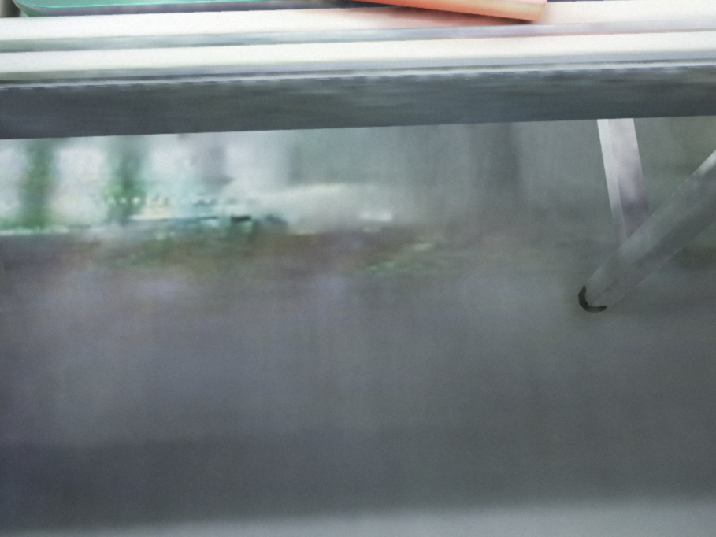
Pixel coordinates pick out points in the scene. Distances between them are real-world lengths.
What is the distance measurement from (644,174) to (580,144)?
0.118m

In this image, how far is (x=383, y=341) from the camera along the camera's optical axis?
3.894ft

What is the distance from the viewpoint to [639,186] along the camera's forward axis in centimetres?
102.6

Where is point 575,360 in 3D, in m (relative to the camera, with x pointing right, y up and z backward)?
(0.340, -0.143, -1.177)

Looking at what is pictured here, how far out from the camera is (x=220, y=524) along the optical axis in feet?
3.621

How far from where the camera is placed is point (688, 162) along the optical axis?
1282 millimetres

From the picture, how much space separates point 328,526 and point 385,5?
2.710 feet

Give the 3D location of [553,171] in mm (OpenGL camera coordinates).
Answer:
(331, 165, -1277)

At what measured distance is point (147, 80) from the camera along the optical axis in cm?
46.8

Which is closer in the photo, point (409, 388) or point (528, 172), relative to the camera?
point (409, 388)

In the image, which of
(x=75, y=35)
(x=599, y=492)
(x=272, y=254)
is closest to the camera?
(x=75, y=35)

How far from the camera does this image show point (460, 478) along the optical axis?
1.123 m

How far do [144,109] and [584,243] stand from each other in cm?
90.6

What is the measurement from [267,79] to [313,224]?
2.584 ft

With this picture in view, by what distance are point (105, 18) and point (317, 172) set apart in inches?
31.90

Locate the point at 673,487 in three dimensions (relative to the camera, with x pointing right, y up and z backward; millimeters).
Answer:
(469, -326, -1119)

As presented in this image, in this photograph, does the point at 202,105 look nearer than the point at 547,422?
Yes

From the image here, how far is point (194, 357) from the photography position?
117.9cm

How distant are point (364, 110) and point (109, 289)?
0.826 meters

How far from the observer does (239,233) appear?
1.242m

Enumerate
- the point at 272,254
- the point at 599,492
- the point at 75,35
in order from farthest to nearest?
the point at 272,254 → the point at 599,492 → the point at 75,35

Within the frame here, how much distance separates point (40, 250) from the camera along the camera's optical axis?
123.3cm

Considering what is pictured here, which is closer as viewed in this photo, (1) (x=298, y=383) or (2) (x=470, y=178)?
(1) (x=298, y=383)
